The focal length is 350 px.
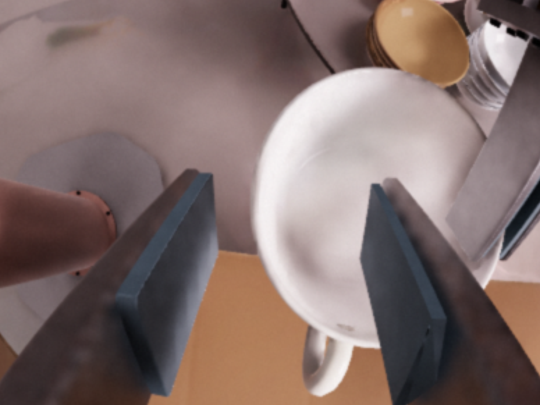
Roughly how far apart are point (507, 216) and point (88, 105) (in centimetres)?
96.7

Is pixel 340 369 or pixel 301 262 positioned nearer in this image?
pixel 340 369

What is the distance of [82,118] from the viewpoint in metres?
0.821

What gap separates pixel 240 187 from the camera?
0.844 metres

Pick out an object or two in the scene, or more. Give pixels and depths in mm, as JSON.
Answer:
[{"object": "tan bowl", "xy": [408, 29], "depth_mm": 384}]

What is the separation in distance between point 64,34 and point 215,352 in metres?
1.055

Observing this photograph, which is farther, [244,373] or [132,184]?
[132,184]

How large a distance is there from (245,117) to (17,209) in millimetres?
590

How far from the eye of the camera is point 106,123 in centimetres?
82.6

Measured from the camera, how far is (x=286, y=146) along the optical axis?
12.6 centimetres

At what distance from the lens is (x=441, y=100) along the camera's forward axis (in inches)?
4.26

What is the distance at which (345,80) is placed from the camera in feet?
0.341

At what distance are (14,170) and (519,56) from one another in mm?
1153

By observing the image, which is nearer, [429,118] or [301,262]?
[429,118]

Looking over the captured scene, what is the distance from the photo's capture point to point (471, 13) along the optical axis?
418 millimetres

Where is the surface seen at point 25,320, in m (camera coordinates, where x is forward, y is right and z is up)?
(0.756, -0.684, -0.320)

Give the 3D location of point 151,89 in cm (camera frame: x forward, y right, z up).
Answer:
(84.4, -31.5, 29.8)

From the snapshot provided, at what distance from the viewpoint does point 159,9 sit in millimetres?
867
